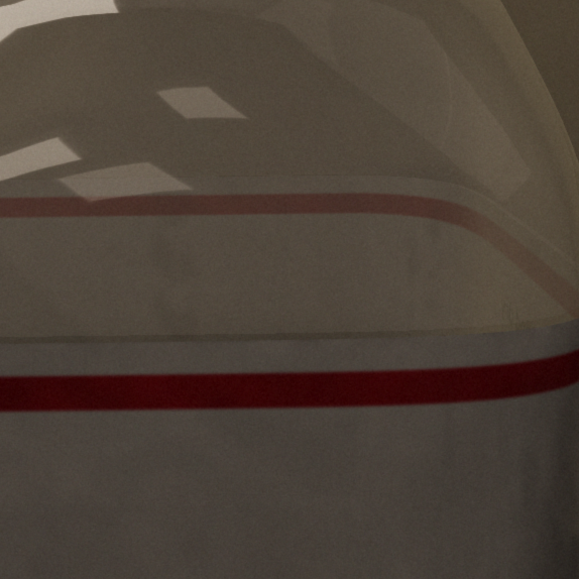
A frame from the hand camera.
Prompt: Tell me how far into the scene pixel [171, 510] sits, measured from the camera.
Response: It's 2.7 in away.

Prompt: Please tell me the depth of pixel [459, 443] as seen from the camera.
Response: Its depth is about 2.8 in.

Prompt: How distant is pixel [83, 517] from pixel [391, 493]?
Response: They're about 0.7 in apart.

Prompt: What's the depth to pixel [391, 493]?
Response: 2.8 in.

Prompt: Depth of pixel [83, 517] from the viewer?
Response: 2.7 in, roughly.

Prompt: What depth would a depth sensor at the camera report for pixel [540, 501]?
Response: Close to 2.9 in.

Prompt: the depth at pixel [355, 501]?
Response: Close to 2.8 in.

